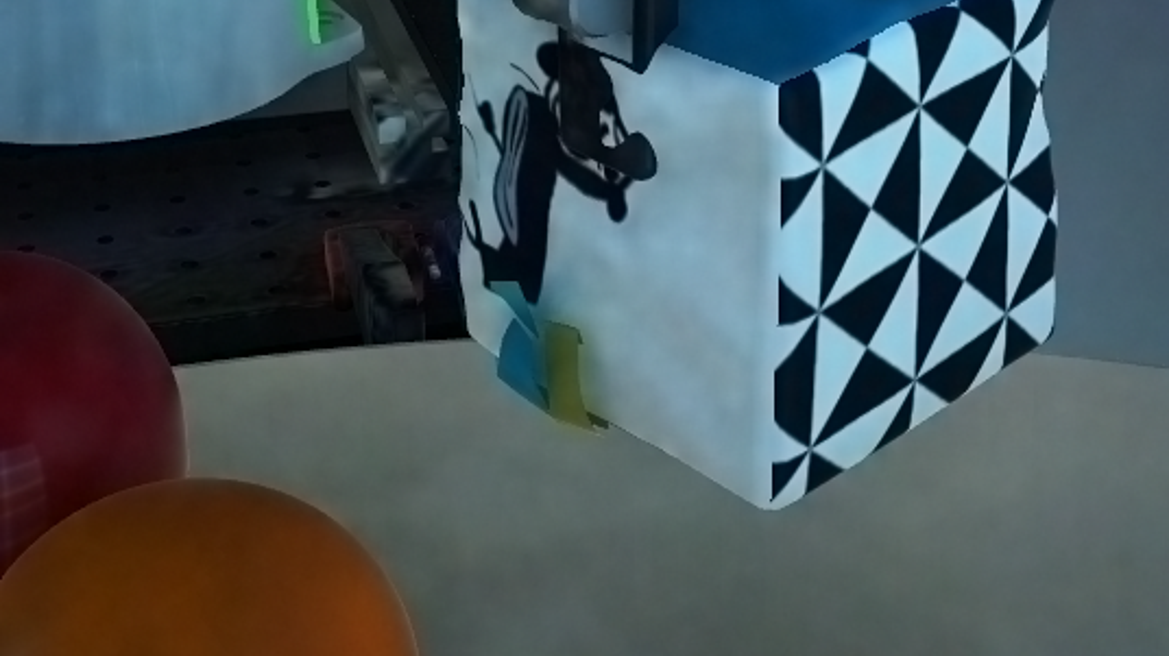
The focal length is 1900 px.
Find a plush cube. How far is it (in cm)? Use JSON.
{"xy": [897, 64], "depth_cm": 30.5}
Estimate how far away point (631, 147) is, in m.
0.310
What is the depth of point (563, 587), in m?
0.381
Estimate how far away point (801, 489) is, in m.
0.315
